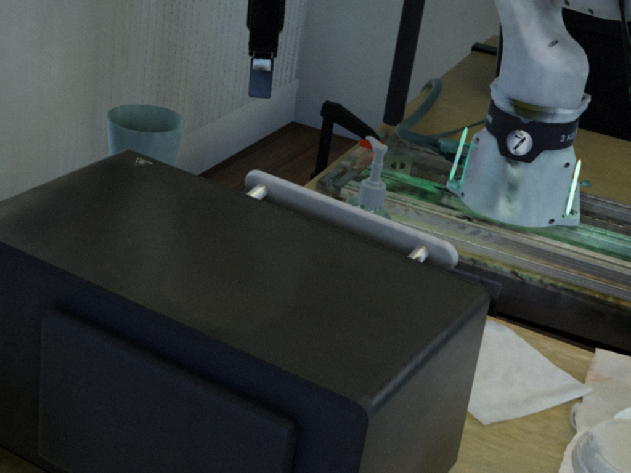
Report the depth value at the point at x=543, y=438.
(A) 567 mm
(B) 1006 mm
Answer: B
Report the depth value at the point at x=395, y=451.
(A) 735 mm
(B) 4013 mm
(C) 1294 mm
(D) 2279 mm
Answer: A
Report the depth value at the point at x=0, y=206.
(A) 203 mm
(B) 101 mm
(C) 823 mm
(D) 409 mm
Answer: C
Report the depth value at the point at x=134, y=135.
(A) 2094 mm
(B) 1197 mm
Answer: B
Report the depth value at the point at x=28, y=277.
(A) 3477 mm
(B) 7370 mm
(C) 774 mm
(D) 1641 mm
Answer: C
